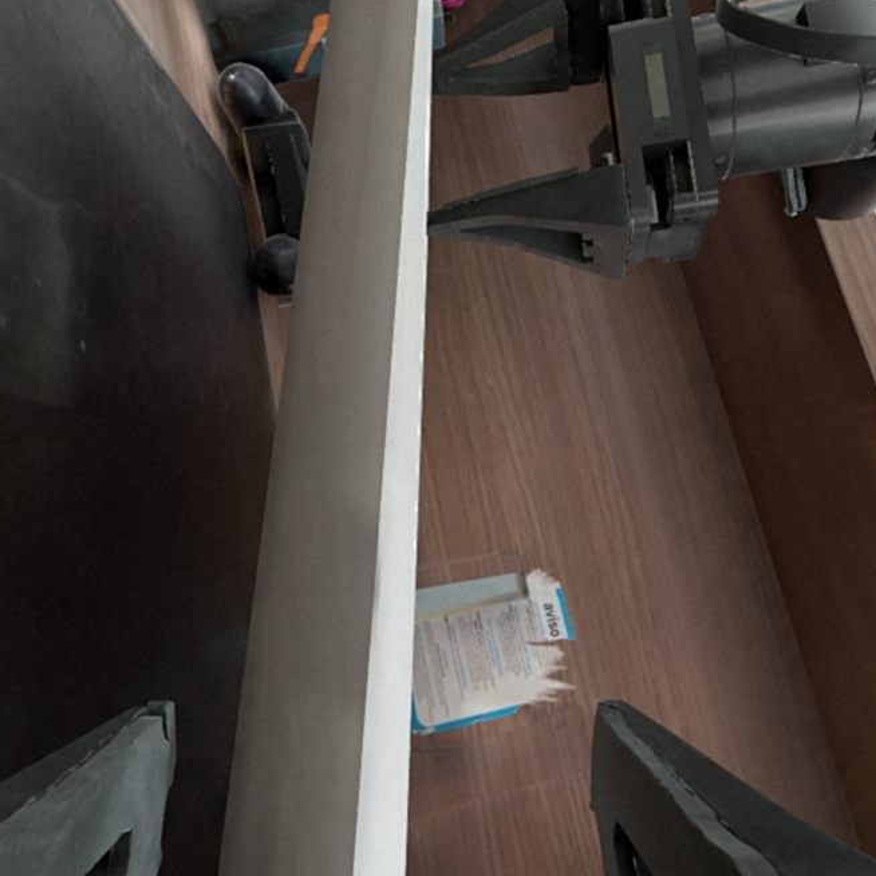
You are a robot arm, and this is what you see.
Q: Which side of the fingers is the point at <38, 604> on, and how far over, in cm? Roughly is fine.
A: Left 7 cm.
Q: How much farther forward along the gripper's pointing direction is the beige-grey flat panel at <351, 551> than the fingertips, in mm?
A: 10 mm.
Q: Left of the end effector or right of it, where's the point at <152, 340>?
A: Left.
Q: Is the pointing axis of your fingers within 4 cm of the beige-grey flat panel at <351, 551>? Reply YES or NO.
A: YES.
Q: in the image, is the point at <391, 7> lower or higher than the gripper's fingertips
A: Higher.
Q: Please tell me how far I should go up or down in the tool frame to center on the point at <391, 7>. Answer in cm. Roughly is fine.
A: Up 11 cm.
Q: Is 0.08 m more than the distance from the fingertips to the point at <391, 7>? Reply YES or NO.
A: NO.
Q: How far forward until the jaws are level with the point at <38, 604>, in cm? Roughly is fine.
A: 5 cm.
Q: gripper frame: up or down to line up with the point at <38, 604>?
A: Down.
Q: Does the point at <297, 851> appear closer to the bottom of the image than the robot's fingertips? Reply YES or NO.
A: YES.
